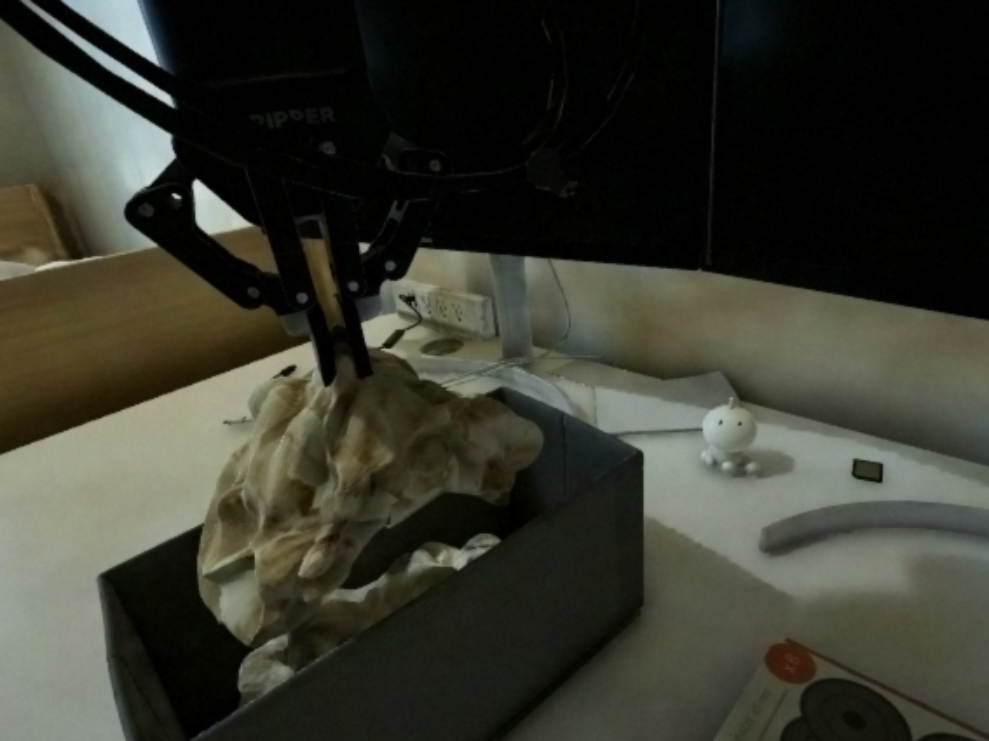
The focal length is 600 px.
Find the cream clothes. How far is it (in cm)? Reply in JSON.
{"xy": [293, 515], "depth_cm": 26.8}
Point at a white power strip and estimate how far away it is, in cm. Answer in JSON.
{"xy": [449, 311], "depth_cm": 93.5}
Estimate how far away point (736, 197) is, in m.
0.454
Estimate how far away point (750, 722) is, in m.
0.302
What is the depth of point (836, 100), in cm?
37.9
